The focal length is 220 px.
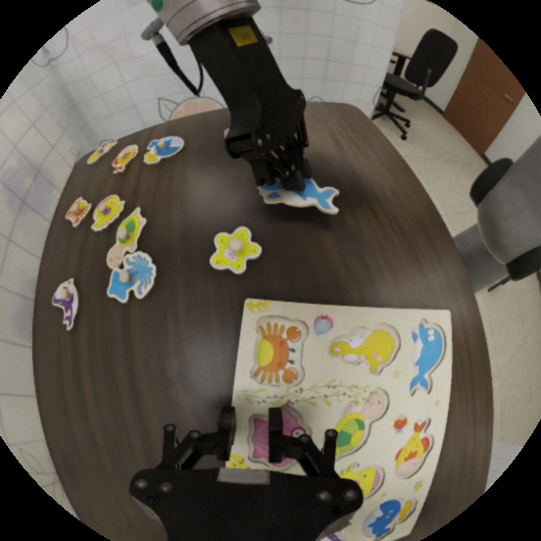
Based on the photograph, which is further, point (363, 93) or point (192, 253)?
point (363, 93)

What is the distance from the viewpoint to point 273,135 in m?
0.121

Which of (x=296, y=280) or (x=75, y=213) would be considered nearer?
(x=296, y=280)

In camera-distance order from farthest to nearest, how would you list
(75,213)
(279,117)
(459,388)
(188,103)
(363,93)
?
(363,93), (188,103), (75,213), (459,388), (279,117)

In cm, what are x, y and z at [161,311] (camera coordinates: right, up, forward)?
(-10.2, -3.9, 18.3)

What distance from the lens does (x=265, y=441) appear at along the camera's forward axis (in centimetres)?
14.2

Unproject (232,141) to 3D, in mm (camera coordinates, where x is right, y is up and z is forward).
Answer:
(-24, 84, 122)

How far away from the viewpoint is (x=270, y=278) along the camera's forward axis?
197 millimetres

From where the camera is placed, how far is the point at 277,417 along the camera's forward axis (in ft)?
0.341

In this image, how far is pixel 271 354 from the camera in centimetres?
17.0

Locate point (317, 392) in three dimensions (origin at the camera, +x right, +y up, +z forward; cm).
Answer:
(3.8, -10.0, 15.5)

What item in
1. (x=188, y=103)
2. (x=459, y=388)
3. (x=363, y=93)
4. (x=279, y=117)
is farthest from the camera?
(x=363, y=93)

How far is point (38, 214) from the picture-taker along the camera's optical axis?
0.197m

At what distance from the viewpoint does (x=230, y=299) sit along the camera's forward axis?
0.620ft

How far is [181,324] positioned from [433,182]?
1.914 metres

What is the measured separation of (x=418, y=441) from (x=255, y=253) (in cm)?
25.9

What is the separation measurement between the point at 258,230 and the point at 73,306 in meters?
0.236

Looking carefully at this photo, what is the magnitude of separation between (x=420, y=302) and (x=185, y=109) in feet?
2.064

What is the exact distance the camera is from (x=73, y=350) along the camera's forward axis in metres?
0.161

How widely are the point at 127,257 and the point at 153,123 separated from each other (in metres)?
0.472

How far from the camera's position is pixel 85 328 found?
0.561 feet

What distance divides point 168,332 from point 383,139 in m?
0.417

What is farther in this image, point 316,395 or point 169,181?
point 169,181
